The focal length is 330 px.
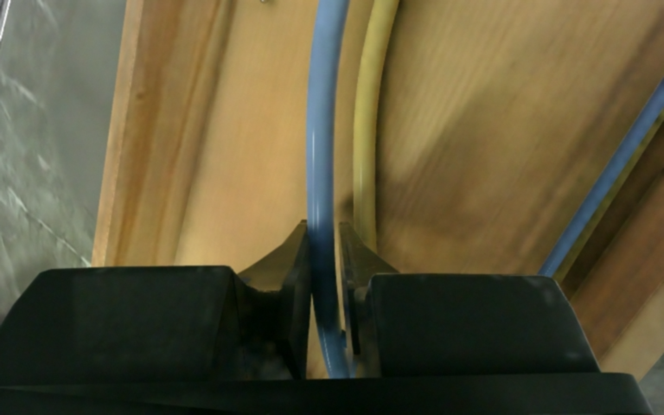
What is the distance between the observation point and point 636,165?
124 millimetres

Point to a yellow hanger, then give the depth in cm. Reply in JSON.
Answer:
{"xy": [361, 174], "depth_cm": 15.5}

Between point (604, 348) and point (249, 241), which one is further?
point (249, 241)

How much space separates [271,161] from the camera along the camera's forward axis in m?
0.184

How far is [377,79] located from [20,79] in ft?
1.003

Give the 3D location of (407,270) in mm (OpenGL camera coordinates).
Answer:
(38, -32, -166)

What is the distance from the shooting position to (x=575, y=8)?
0.123 m

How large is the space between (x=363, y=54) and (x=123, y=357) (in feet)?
0.475

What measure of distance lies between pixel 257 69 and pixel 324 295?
4.94 inches

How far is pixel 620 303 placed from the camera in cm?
10.5

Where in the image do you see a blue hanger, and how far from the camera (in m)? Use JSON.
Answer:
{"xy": [335, 351], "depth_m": 0.135}

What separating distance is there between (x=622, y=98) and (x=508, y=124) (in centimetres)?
3.8

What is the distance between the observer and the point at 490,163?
0.143m

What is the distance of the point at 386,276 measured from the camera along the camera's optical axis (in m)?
0.038

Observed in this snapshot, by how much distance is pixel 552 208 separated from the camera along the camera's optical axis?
0.450ft

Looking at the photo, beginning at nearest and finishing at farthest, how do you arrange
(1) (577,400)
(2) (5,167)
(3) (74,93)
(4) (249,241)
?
(1) (577,400) < (4) (249,241) < (3) (74,93) < (2) (5,167)

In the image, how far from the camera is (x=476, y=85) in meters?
0.140

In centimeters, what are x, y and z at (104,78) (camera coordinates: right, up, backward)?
(-16.1, 9.2, -23.2)

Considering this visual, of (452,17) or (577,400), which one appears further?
(452,17)
